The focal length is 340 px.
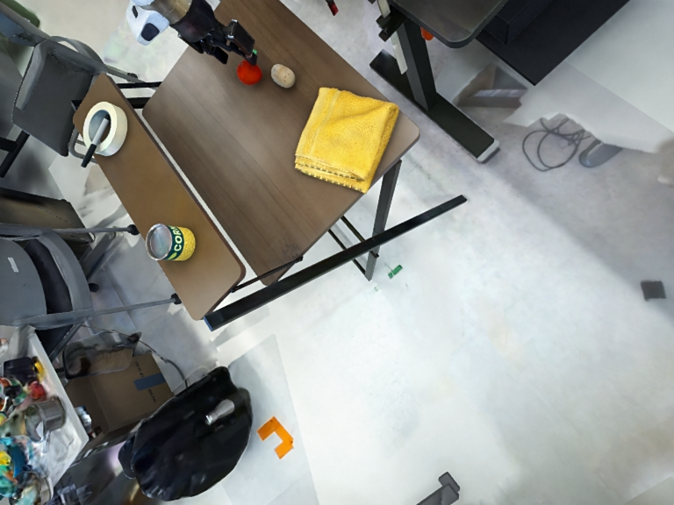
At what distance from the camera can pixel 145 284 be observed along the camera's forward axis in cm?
186.9

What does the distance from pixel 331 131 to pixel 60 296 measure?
54.40 inches

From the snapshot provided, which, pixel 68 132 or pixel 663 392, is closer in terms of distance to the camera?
pixel 663 392

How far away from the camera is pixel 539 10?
1.046 meters

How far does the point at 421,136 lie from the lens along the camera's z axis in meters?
1.340

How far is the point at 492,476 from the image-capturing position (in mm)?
1161

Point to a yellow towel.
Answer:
[351, 151]

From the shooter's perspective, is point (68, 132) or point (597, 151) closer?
point (597, 151)

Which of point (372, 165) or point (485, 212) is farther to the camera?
point (485, 212)

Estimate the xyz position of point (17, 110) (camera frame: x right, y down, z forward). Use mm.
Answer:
(-1508, -670, 1608)

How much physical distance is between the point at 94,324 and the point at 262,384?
120.6 cm

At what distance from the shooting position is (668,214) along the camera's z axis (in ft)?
3.389

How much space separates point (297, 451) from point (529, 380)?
96.1 centimetres

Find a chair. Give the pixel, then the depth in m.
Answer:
(52, 277), 1.410 m

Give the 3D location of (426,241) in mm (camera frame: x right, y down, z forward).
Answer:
(341, -42, 1304)

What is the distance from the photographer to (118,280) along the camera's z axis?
6.408ft

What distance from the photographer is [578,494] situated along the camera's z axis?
1.067 meters

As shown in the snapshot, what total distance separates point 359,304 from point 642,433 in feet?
3.155

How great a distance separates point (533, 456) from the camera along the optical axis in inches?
44.13

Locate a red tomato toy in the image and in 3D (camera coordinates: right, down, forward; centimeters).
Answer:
(246, 71), at (-19.7, -39.4, 73.9)
